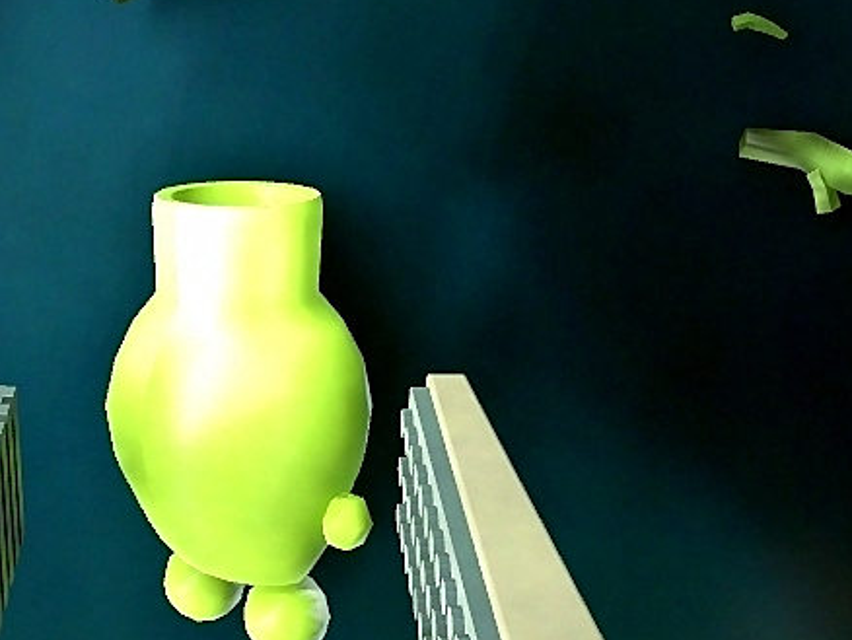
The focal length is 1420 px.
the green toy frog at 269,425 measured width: 3.1 centimetres.
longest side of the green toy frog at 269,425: 5.1 centimetres.
